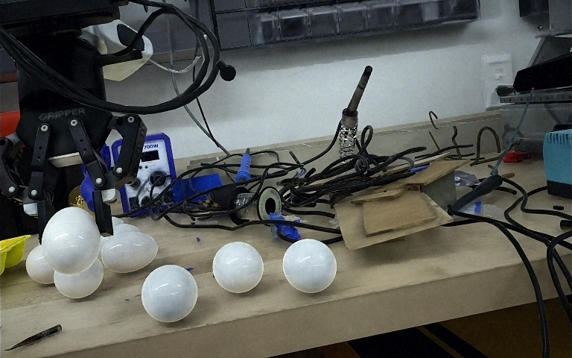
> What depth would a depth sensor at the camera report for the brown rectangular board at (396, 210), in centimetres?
55.1
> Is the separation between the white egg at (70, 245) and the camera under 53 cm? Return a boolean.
true
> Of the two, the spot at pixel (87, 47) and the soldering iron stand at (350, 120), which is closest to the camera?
spot at pixel (87, 47)
